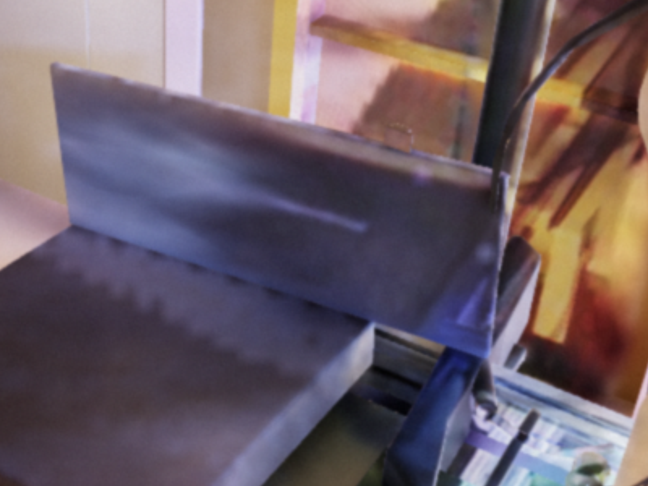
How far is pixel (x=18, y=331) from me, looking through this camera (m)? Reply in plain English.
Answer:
From the lens, pixel (x=18, y=331) is about 0.819 m away.
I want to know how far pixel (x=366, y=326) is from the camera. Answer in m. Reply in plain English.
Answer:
From the lens, pixel (x=366, y=326) is about 0.825 m away.
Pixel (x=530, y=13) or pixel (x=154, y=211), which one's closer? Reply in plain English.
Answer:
Between pixel (x=154, y=211) and pixel (x=530, y=13), the one closer to the camera is pixel (x=530, y=13).
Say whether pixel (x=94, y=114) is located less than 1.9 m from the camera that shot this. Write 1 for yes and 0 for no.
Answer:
1
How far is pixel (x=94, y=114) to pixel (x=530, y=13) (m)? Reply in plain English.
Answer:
From pixel (x=94, y=114) to pixel (x=530, y=13) it is 0.361 m.
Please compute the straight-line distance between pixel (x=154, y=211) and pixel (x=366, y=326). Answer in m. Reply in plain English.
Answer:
The straight-line distance between pixel (x=154, y=211) and pixel (x=366, y=326) is 0.205 m.
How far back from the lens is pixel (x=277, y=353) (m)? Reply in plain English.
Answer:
From the lens, pixel (x=277, y=353) is about 0.793 m away.
